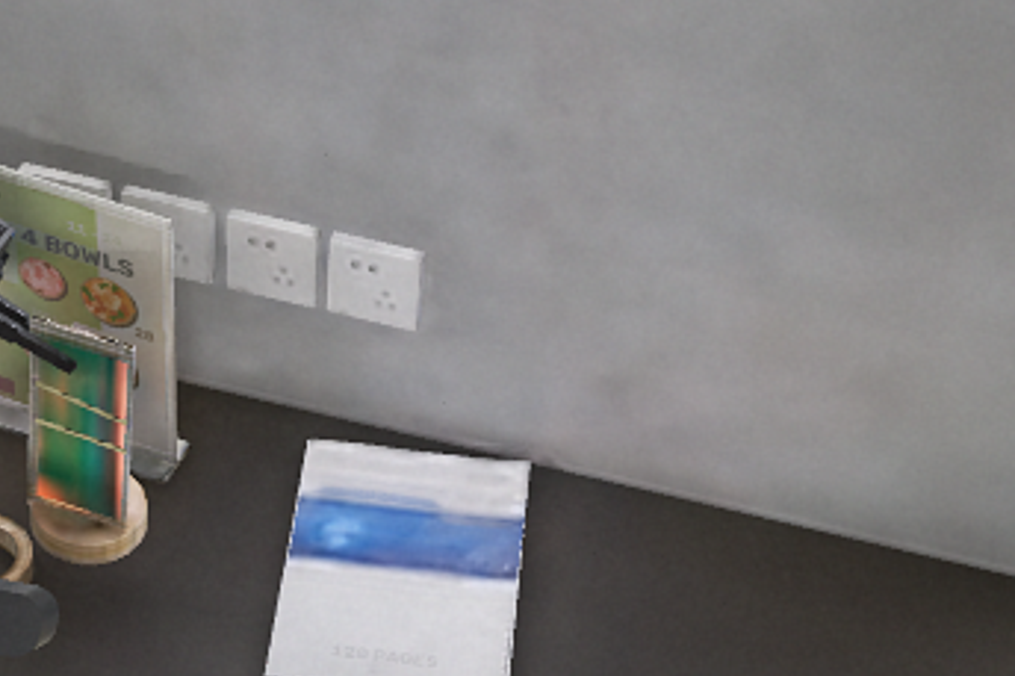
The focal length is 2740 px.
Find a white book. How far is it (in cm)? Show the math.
Pixel: (420, 568)
Opposite edges: (283, 565), (515, 590)
Apparent size = sqrt((515 - 283)^2 + (590 - 565)^2) = 233 px
Physical size: about 21.4 cm
Distance from the camera = focal length * physical size / apparent size = 2740 * 21.4 / 233 = 251.7 cm
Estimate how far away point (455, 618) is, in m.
2.47
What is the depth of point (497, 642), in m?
2.44
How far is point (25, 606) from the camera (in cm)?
177.5
